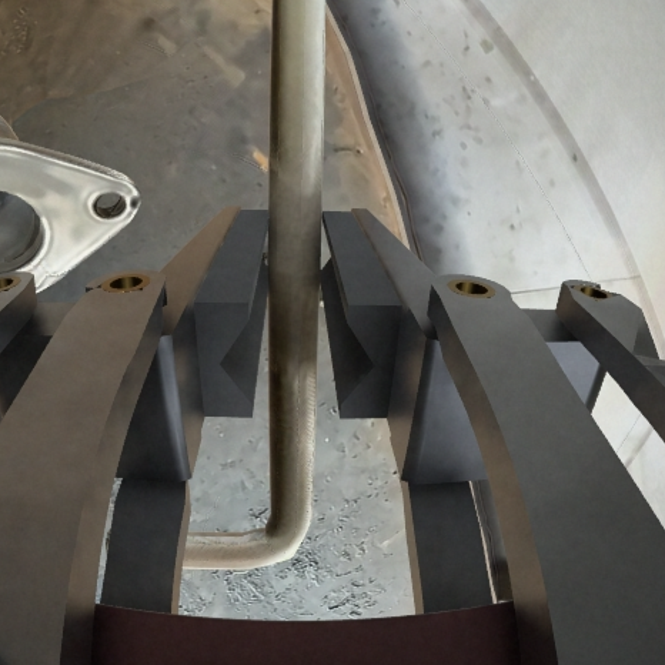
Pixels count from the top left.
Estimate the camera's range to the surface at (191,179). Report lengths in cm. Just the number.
26.9

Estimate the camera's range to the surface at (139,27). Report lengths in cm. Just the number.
24.0

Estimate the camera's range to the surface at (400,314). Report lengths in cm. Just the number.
6.4

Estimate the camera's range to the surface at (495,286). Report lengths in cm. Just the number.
5.5

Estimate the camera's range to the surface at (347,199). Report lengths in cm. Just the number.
31.4

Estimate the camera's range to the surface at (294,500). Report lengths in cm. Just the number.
13.3

